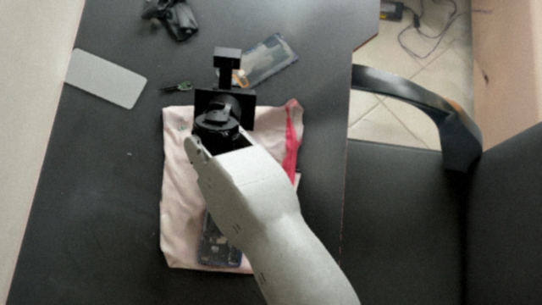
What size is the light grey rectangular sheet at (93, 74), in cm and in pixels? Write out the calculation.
Real size ~ 15.7 cm
Edges: (67, 63), (139, 94)
Size in the image = sqrt((139 - 67)**2 + (94 - 63)**2) = 78 px
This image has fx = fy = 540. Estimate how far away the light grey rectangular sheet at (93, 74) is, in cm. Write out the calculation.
Depth = focal length * real size / size in the image = 540 * 15.7 / 78 = 108.7 cm
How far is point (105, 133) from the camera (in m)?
0.999
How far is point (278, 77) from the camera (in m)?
1.054
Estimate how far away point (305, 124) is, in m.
1.025
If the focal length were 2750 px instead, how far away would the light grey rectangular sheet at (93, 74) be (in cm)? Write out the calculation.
Depth = focal length * real size / size in the image = 2750 * 15.7 / 78 = 553.5 cm
